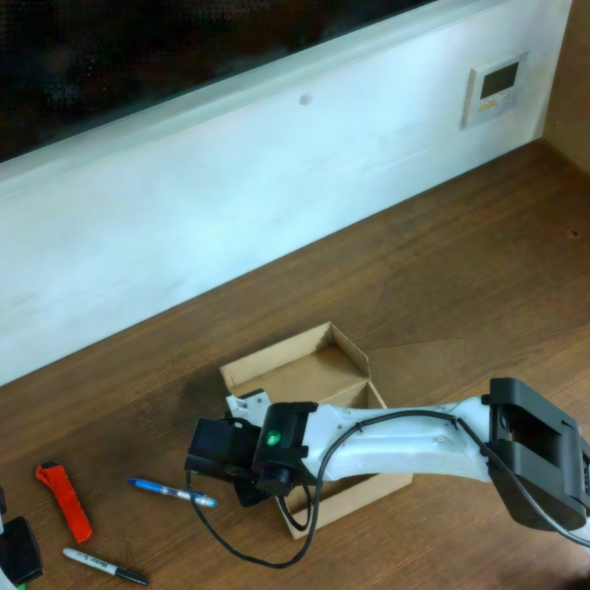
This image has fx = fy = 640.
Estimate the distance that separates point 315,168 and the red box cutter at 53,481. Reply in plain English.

About 66.5 cm.

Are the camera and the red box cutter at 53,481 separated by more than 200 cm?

no

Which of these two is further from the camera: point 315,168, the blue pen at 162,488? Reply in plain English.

The farther one is point 315,168.

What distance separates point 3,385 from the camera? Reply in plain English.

It's about 110.6 cm away.

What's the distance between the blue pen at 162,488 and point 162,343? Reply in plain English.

27.1 cm

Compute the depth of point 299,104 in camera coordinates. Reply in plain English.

It's about 101.1 cm away.

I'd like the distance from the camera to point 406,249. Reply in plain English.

124.4 cm or so.

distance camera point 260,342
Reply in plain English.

Looks like 113.1 cm.

